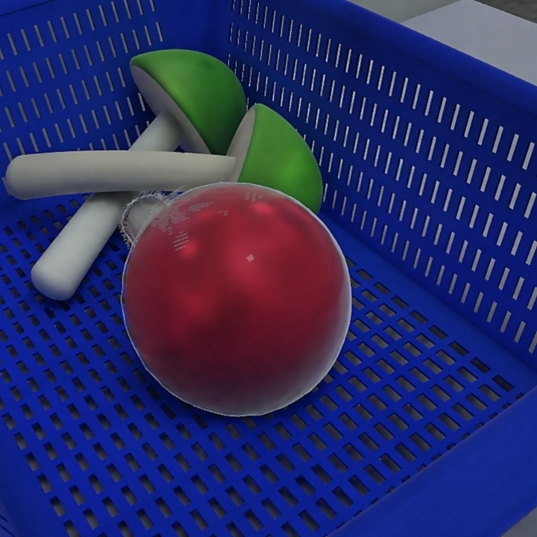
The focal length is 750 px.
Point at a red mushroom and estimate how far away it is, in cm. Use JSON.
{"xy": [198, 312], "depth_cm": 25.4}
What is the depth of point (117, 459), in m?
0.281
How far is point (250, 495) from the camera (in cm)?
26.6
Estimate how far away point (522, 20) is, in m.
0.587
